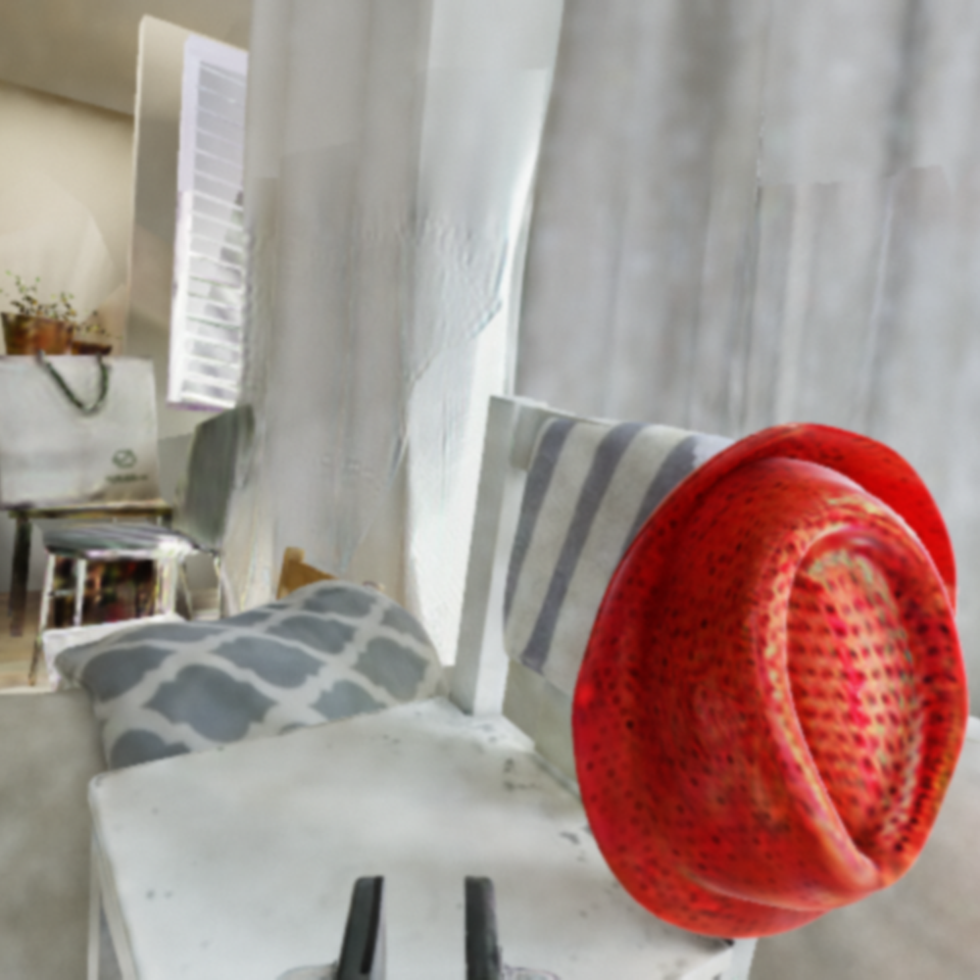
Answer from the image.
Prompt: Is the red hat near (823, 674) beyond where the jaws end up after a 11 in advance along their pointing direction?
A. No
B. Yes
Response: A

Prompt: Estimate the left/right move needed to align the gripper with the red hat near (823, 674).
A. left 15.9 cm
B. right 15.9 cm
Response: B

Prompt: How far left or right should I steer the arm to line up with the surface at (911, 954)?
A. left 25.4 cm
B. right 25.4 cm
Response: B

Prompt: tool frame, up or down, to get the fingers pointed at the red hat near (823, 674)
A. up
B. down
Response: A

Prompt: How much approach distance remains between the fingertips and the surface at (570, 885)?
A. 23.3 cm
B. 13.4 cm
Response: A

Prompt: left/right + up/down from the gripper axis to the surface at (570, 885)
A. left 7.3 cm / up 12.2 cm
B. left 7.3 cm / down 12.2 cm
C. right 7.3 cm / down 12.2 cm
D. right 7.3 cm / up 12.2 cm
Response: C

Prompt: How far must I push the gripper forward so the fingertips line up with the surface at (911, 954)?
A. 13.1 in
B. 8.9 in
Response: B

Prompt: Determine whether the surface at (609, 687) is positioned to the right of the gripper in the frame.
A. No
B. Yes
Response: B

